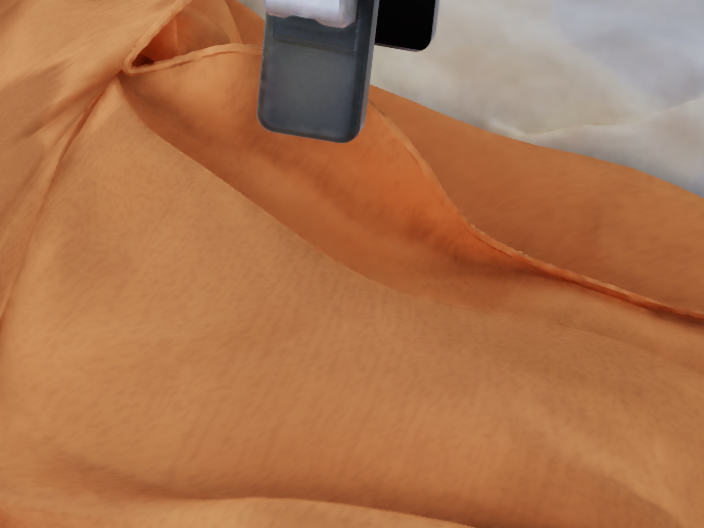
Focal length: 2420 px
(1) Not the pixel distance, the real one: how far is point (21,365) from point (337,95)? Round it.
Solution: 9 centimetres.
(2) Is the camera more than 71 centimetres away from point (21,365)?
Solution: No.
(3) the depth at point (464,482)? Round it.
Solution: 48 centimetres.
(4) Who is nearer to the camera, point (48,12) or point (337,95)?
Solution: Point (337,95).
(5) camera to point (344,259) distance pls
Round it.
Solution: 54 centimetres.
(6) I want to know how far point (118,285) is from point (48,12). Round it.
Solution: 9 centimetres.
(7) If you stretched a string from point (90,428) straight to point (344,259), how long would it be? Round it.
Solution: 7 centimetres.
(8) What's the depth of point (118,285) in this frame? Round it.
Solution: 51 centimetres.
